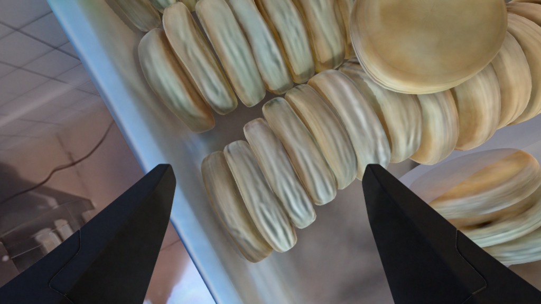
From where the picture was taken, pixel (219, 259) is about 18.1 centimetres away.
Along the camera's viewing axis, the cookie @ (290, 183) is 19.5 centimetres out.
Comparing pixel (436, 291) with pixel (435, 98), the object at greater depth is pixel (435, 98).
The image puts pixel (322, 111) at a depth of 19.1 centimetres.
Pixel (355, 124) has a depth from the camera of 19.1 centimetres.
